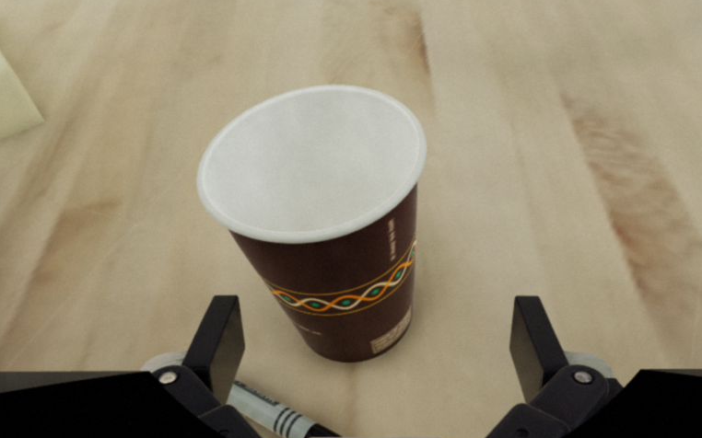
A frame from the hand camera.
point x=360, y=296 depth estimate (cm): 24.0
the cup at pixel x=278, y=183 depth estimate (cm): 28.0
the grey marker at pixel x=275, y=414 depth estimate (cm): 26.0
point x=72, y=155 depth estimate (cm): 44.3
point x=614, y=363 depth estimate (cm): 26.2
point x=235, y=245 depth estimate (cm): 35.4
